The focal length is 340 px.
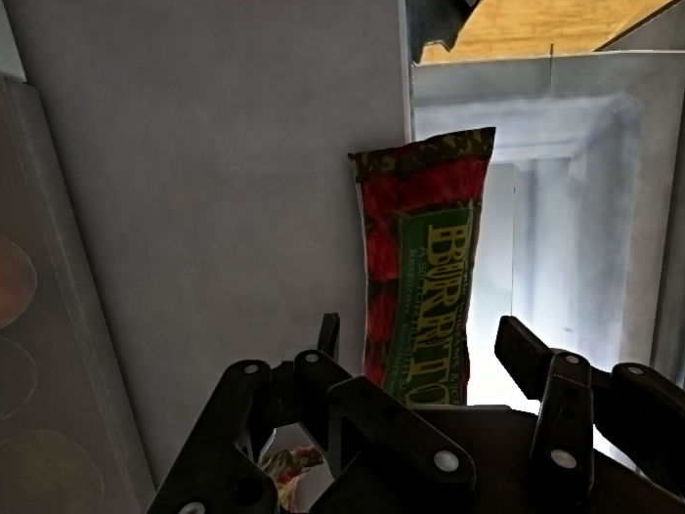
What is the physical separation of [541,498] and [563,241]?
1.150 ft

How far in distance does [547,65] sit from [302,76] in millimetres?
202

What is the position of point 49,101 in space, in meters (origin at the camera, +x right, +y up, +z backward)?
(-0.155, 0.080, -0.207)

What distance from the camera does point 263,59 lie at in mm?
201

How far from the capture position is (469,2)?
21.2cm

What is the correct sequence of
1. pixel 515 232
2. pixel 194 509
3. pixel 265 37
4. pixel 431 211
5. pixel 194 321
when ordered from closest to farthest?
pixel 194 509 → pixel 431 211 → pixel 265 37 → pixel 194 321 → pixel 515 232

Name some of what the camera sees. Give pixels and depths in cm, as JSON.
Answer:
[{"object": "burrito packet", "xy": [433, 242], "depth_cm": 16.0}]

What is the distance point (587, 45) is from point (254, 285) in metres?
1.272

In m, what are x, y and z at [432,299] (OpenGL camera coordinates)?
(0.046, -0.022, -0.161)

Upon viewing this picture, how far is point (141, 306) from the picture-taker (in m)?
0.221

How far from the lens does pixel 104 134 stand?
0.683 ft

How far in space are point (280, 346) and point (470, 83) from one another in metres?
0.246

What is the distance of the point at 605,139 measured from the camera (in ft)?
0.991

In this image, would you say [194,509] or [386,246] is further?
[386,246]

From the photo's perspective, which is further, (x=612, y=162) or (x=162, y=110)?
(x=612, y=162)

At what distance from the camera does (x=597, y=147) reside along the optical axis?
12.11 inches

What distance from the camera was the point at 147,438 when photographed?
0.233 m

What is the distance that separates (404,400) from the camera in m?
0.174
